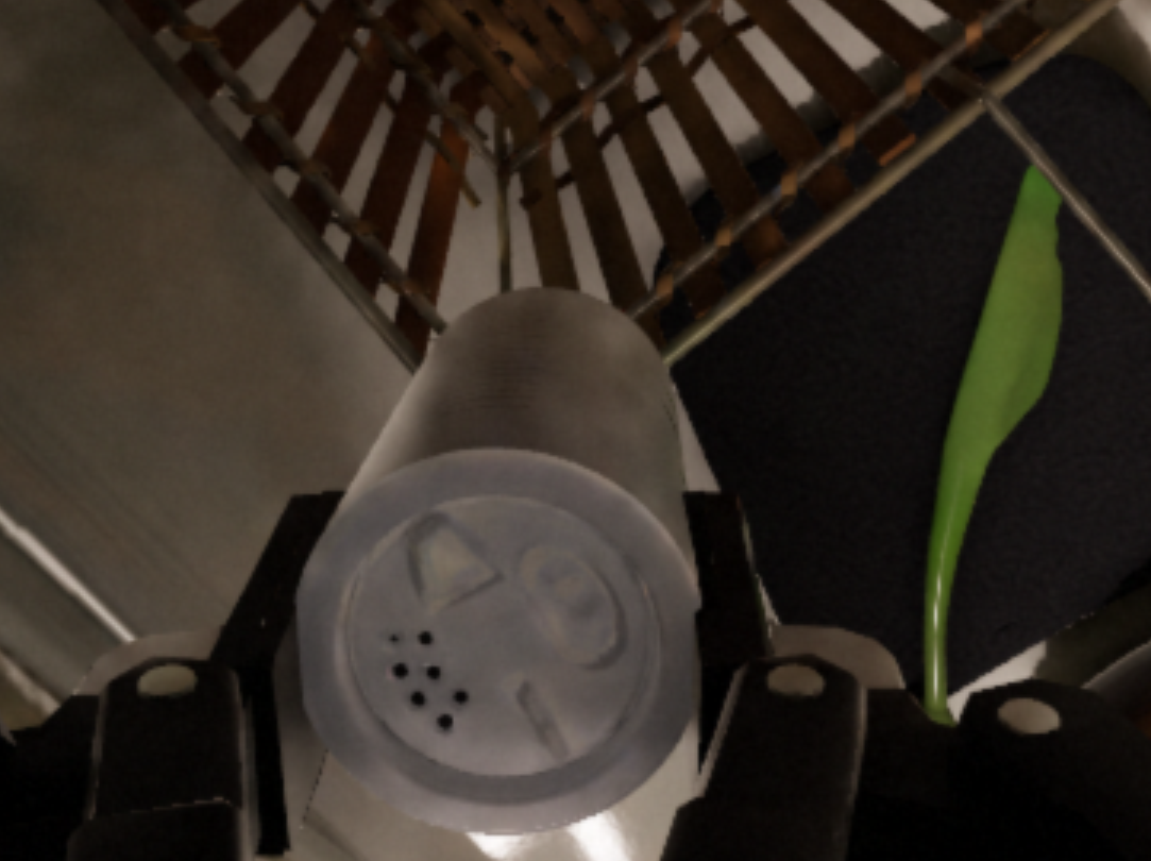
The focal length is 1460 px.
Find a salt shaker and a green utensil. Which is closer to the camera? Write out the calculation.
Salt shaker: pixel (505, 658), depth ≈ 14.5 cm
Green utensil: pixel (1002, 393), depth ≈ 36.3 cm
Depths: 14.5 < 36.3
Closer: salt shaker
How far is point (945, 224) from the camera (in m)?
0.355
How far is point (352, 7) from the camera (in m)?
0.336
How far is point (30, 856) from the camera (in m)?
0.119
